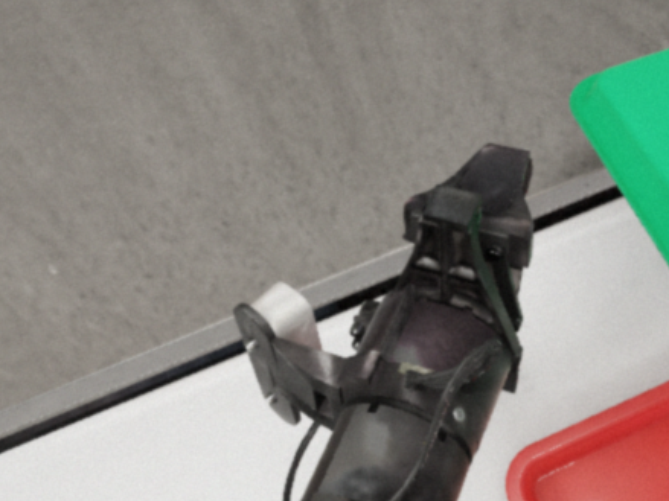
> Distance from camera to point (547, 130): does it exceed 39 cm?
Yes
> Distance from camera to point (131, 90): does it exceed 200 cm?
No
> Distance from camera to point (319, 137): does it exceed 90 cm?
No
> Distance from camera to point (61, 293): does it exceed 38 cm?
Yes
> Distance from camera to point (262, 61): does it exceed 100 cm?
No
> Distance from camera to point (657, 445): does it exceed 120 cm?
No
> Where along the depth axis is point (29, 352), counting from the camera? Answer in a sentence.
I'd estimate 70.6 cm.
